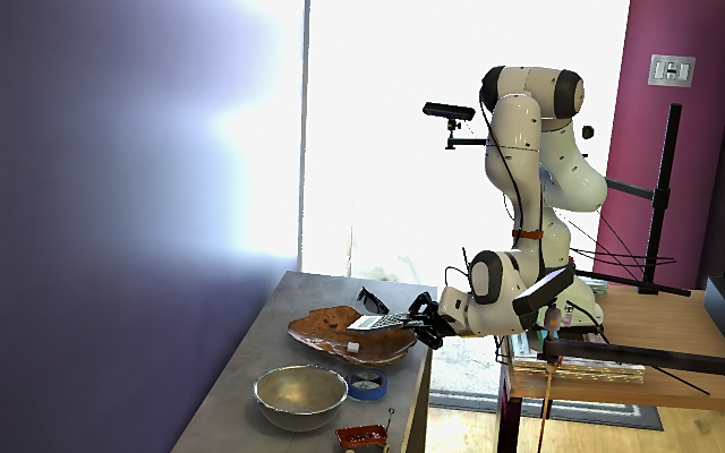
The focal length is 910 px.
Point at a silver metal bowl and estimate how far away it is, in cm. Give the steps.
Location: (306, 387)
Edge pixels: (255, 398), (345, 398)
Apparent span = 345 - 255 = 90 px
Physical span ≈ 18.4 cm
Distance from the camera = focal length * physical span / apparent span = 910 * 18.4 / 90 = 186.0 cm
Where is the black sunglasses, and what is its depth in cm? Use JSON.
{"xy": [373, 300], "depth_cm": 241.1}
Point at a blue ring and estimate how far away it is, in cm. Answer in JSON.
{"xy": [381, 378], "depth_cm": 203.5}
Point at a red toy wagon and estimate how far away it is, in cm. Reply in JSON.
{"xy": [375, 428], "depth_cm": 183.4}
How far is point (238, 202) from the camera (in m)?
2.15
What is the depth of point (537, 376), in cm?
207.9
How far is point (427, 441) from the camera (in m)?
3.19
